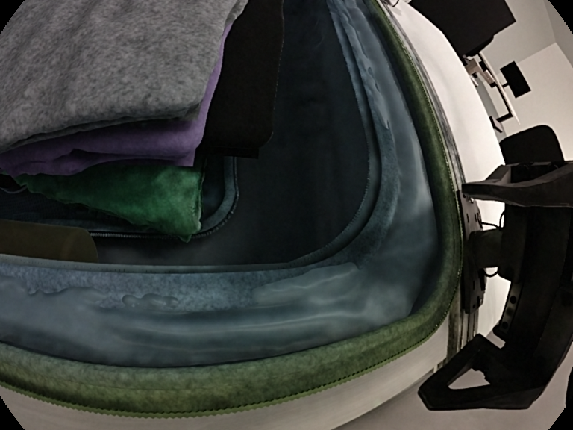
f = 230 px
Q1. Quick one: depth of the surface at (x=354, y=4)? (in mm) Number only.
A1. 143

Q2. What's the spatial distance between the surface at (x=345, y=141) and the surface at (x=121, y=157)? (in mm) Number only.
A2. 171

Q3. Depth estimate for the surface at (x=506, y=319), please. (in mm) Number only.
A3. 97

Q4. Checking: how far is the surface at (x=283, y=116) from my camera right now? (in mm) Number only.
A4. 207

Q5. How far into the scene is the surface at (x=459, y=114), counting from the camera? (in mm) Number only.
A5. 418

